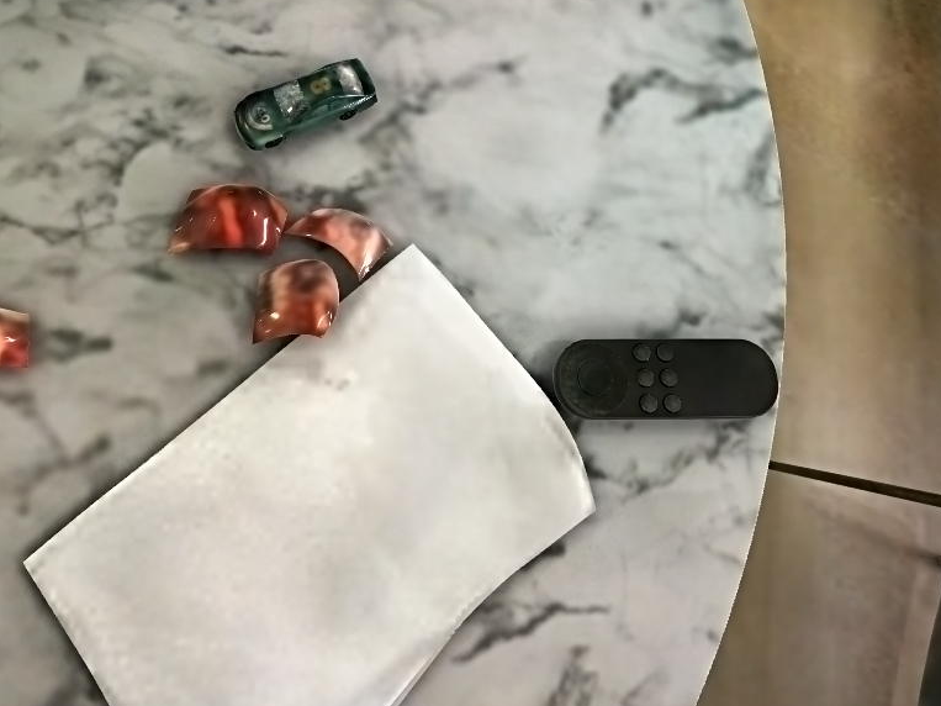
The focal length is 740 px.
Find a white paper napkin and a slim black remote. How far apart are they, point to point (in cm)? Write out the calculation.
White paper napkin: pixel (246, 612), depth ≈ 31.2 cm
Slim black remote: pixel (607, 363), depth ≈ 35.0 cm
Difference across the image ≈ 19.3 cm
Depth difference = 35.0 - 31.2 = 3.8 cm
Straight-line distance = √(difference across the image² + depth difference²) = √(19.3² + 3.8²) = 19.7 cm
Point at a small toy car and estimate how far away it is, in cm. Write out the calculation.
Location: (342, 94)
Edge pixels: (236, 130), (371, 79)
Apparent size = √((371 - 236)² + (130 - 79)²) = 144 px
Physical size ≈ 7.2 cm
Depth = focal length · physical size / apparent size = 740 · 7.2 / 144 = 37.0 cm
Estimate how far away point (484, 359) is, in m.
0.350
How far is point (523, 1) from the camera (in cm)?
41.1
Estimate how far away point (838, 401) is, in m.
1.201
